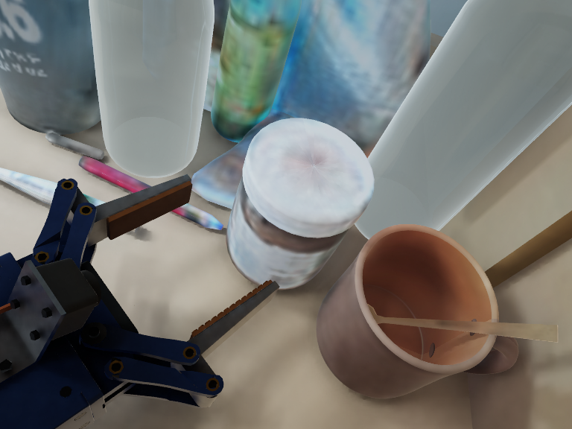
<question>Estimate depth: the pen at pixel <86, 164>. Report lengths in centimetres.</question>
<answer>35.1 centimeters</answer>
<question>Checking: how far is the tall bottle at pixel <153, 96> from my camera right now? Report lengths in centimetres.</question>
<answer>29.3 centimeters</answer>
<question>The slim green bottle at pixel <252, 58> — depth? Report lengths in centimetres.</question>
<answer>33.3 centimeters</answer>
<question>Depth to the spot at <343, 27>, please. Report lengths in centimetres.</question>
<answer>32.7 centimeters</answer>
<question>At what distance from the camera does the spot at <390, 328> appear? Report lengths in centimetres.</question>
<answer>34.3 centimeters</answer>
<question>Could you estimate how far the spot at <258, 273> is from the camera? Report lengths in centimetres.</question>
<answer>31.9 centimeters</answer>
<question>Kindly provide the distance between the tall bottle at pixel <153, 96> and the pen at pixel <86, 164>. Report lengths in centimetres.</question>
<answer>9.7 centimeters</answer>
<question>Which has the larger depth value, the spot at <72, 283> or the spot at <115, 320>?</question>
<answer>The spot at <115, 320></answer>
